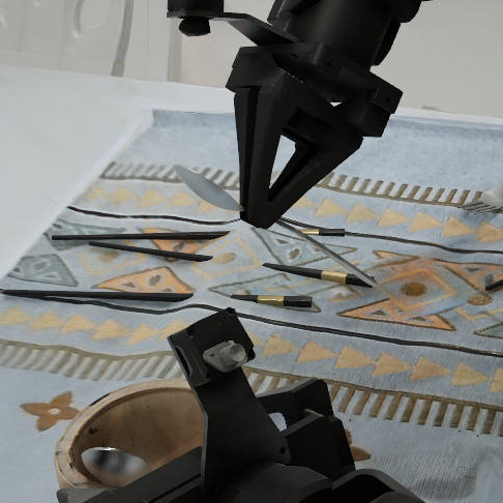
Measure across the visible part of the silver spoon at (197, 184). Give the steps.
Real size ≈ 4.6 cm
Opposite edges: (172, 167), (238, 211)
Size in pixels = √((238 - 172)² + (211 - 167)²) = 79 px
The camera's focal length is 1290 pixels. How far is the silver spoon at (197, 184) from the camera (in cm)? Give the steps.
Distance from the camera = focal length × real size / size in pixels = 1290 × 4.6 / 79 = 75.1 cm
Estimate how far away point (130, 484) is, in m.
0.579
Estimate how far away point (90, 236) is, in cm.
105.5
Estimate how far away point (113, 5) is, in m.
1.412
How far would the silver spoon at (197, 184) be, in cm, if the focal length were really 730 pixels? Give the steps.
Distance from the camera = focal length × real size / size in pixels = 730 × 4.6 / 79 = 42.5 cm
